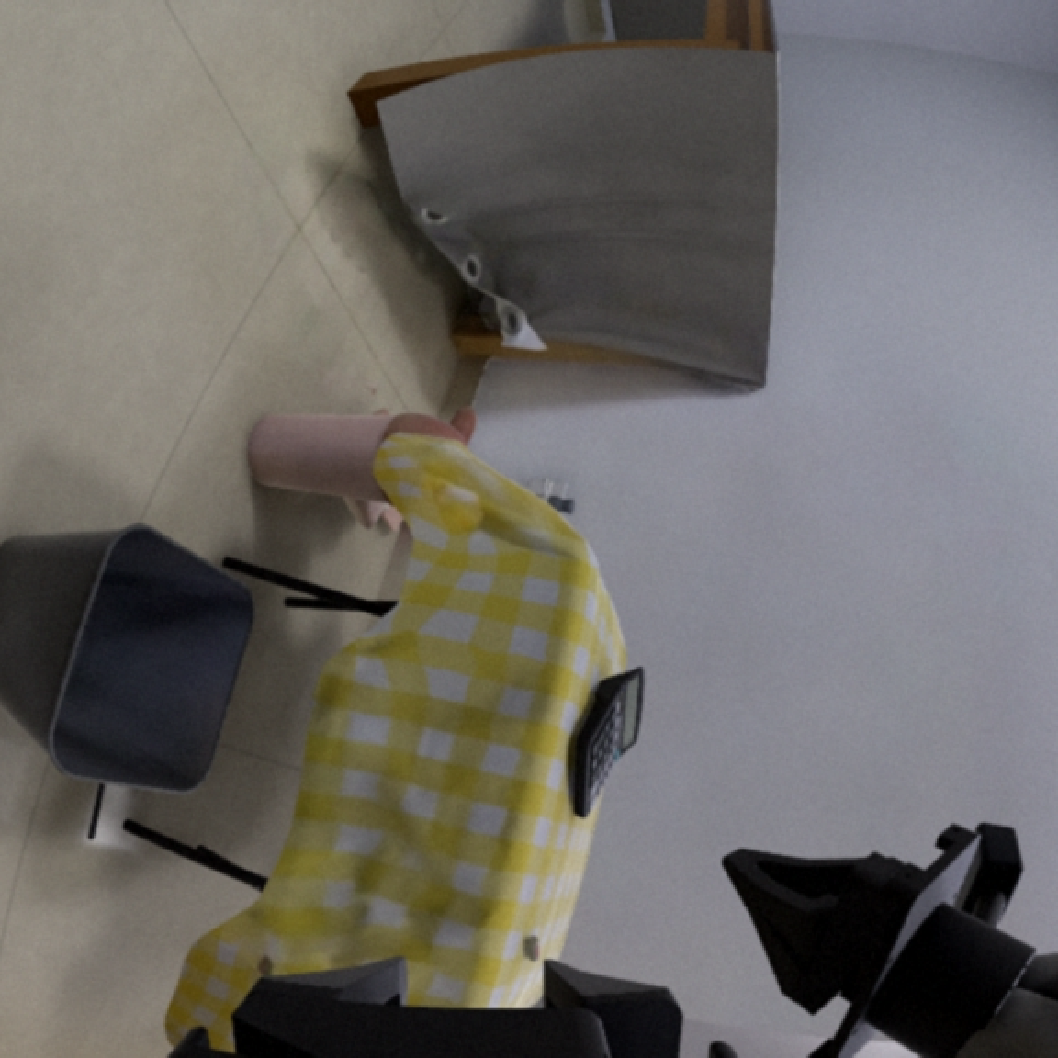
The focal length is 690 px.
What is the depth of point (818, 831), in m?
1.055
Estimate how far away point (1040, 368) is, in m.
1.322
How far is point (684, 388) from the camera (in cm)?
154.5
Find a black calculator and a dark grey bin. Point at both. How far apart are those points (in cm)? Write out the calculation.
Black calculator: pixel (607, 744), depth: about 69.0 cm
Dark grey bin: pixel (146, 698), depth: about 70.2 cm
Offset in the image plane: about 51.9 cm
Depth offset = 70.2 - 69.0 = 1.2 cm
Total distance = sqrt(offset in the image plane^2 + depth offset^2) = sqrt(51.9^2 + 1.2^2) = 51.9 cm
